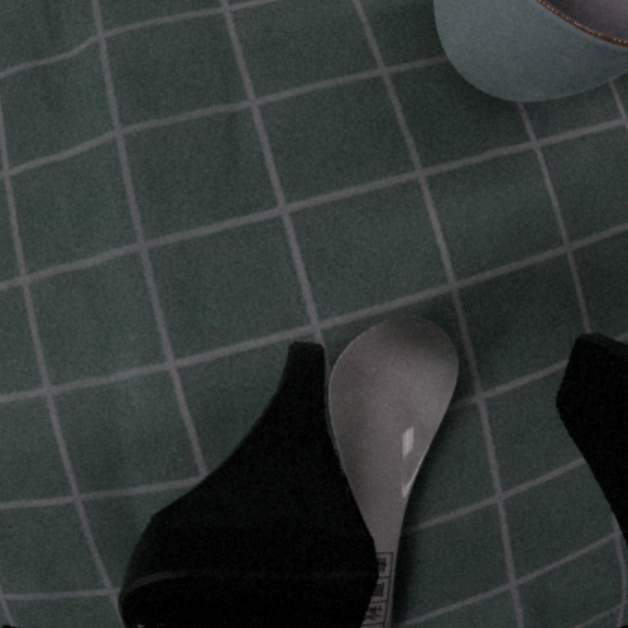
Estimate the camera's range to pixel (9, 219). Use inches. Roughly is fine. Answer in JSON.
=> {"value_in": 6}
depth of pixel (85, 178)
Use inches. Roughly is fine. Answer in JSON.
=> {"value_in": 6}
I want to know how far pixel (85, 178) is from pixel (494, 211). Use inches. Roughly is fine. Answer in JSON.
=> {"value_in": 5}
